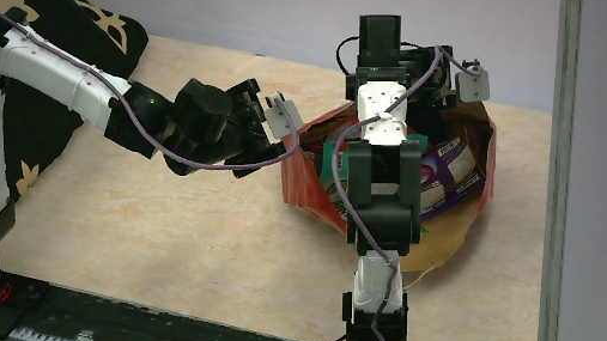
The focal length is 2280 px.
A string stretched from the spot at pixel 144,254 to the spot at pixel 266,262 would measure 0.18m.
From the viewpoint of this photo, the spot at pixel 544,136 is 3.64m away.
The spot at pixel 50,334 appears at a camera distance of 3.22m.
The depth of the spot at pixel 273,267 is 3.35m.
